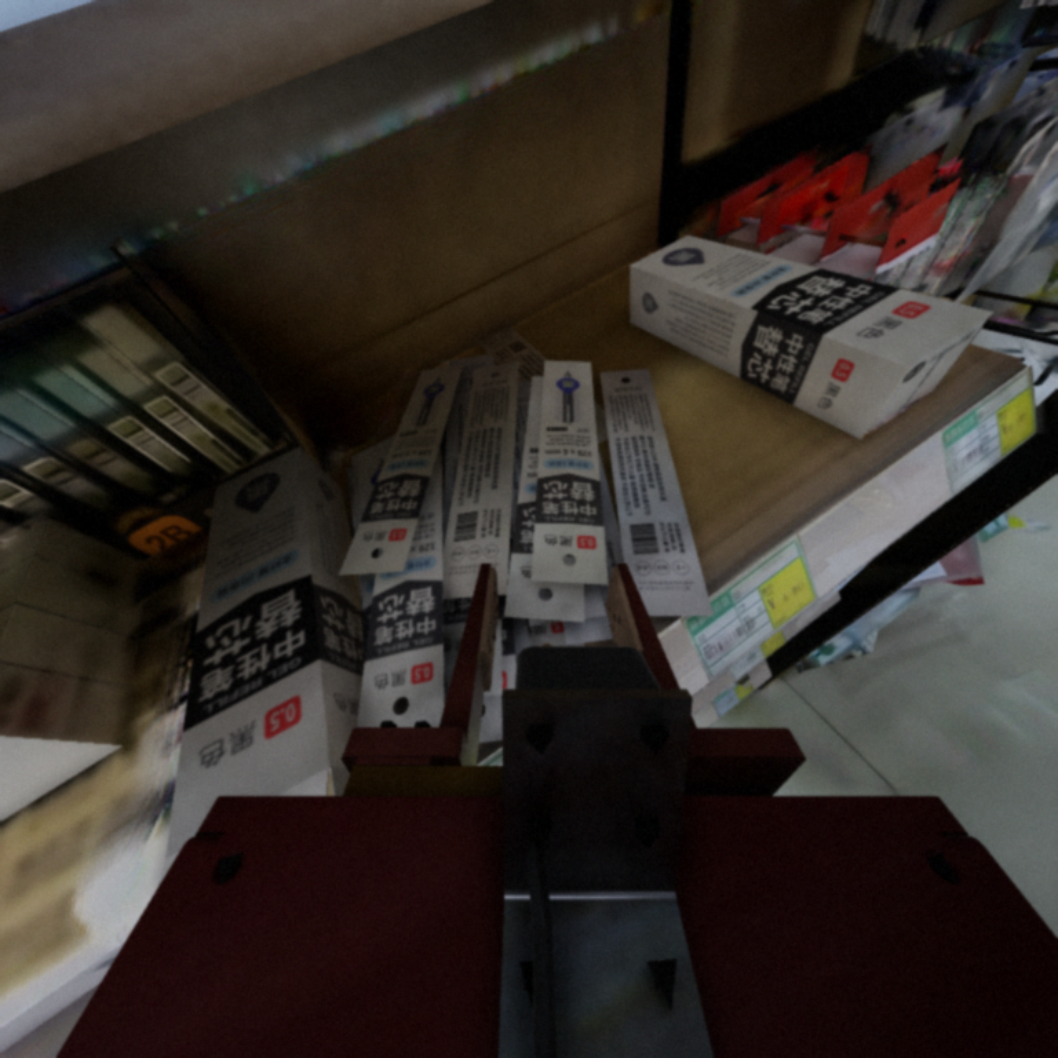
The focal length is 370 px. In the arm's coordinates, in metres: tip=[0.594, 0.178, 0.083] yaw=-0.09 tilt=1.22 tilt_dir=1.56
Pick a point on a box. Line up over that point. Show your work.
Box: at (73, 597)
Spot straight below the gripper: (559, 604)
Offset right in the picture ≈ -0.239 m
Offset up in the picture ≈ 0.012 m
Picture right, in the arm's axes = (cos(yaw), sin(yaw)) = (cos(-0.09), sin(-0.09)) = (0.996, -0.090)
Picture up, in the arm's axes = (-sin(yaw), cos(yaw)) = (0.090, 0.996)
Move = offset right × picture right + offset up × picture up = -0.239 × (0.996, -0.090) + 0.012 × (0.090, 0.996) = (-0.237, 0.033) m
New position = tip + move = (0.594, 0.178) + (-0.237, 0.033) = (0.357, 0.211) m
Length of the move = √((-0.237)² + 0.033²) = 0.239 m
Lined up to begin with (within 0.02 m)? 0.239 ≥ 0.02, so no
